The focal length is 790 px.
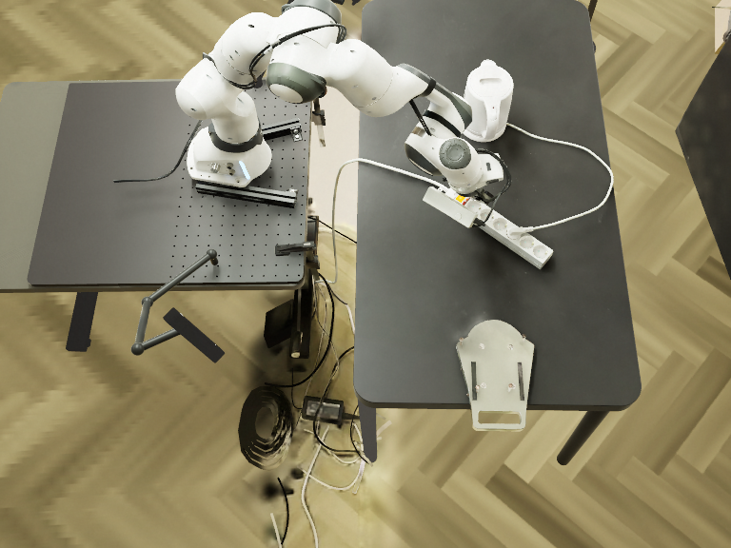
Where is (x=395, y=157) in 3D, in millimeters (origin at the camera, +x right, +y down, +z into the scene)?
(84, -326, 2213)

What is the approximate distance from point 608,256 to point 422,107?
0.677 meters

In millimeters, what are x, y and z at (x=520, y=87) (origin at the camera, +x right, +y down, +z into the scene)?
(452, -547, 2313)

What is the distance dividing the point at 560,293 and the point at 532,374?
23.4cm

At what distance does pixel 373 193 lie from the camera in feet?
7.094

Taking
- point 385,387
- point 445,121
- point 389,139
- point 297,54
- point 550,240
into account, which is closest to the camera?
point 297,54

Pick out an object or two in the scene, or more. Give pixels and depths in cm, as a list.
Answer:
- white power strip (537, 251): 205.0 cm
- white electric kettle (484, 97): 208.0 cm
- metal plate (503, 379): 190.5 cm

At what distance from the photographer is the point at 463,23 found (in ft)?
7.952

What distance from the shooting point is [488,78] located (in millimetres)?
2100

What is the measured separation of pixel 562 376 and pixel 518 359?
0.375 feet

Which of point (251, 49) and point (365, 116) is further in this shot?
point (365, 116)

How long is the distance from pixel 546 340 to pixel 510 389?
170mm

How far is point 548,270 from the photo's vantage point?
6.731ft

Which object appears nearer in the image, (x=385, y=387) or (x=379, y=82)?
(x=379, y=82)

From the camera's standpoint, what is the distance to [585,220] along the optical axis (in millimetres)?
2115

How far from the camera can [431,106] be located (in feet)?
5.881

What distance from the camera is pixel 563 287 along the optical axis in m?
2.030

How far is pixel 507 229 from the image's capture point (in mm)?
2058
